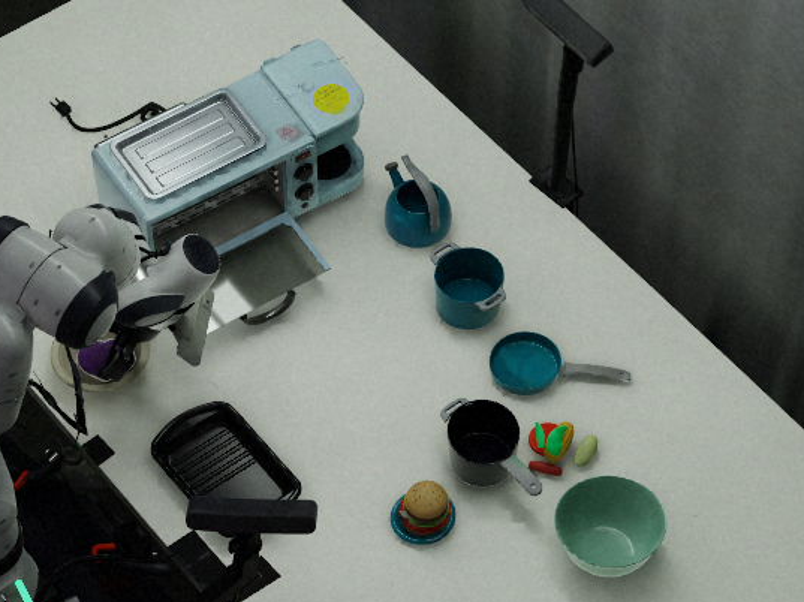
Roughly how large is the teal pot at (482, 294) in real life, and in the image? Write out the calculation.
Actual size ≈ 13.5 cm
Opposite edges: (465, 247), (473, 329)
Size in the image = √((473 − 465)² + (329 − 247)²) = 82 px
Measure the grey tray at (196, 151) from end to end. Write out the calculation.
Actual size ≈ 22.6 cm
Opposite edges: (127, 173), (248, 113)
Size in the image = √((248 − 127)² + (173 − 113)²) = 135 px
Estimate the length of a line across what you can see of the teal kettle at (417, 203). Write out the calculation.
Actual size ≈ 13.9 cm
Opposite edges: (417, 167), (417, 248)
Size in the image = 248 − 167 = 81 px
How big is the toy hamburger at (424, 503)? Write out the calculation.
Actual size ≈ 8.4 cm
Opposite edges: (424, 481), (424, 535)
Size in the image = 535 − 481 = 54 px
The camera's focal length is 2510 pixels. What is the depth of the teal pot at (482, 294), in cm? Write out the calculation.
Distance = focal length × actual size ÷ size in the image = 2510 × 13.5 ÷ 82 = 413.2 cm
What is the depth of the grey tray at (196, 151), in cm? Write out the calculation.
Distance = focal length × actual size ÷ size in the image = 2510 × 22.6 ÷ 135 = 420.2 cm
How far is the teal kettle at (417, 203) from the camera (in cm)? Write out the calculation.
Distance = focal length × actual size ÷ size in the image = 2510 × 13.9 ÷ 81 = 430.7 cm
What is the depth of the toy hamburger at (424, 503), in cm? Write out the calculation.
Distance = focal length × actual size ÷ size in the image = 2510 × 8.4 ÷ 54 = 390.4 cm
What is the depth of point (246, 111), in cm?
408.6
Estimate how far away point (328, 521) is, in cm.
388.9
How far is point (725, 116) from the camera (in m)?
4.011
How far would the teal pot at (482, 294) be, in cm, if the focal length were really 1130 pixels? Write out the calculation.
Distance = focal length × actual size ÷ size in the image = 1130 × 13.5 ÷ 82 = 186.0 cm
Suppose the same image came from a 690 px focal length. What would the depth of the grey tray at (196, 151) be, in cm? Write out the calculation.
Distance = focal length × actual size ÷ size in the image = 690 × 22.6 ÷ 135 = 115.5 cm
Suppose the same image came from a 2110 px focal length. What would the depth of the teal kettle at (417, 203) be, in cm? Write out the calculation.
Distance = focal length × actual size ÷ size in the image = 2110 × 13.9 ÷ 81 = 362.1 cm
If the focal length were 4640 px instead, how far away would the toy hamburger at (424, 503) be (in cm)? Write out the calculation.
Distance = focal length × actual size ÷ size in the image = 4640 × 8.4 ÷ 54 = 721.8 cm
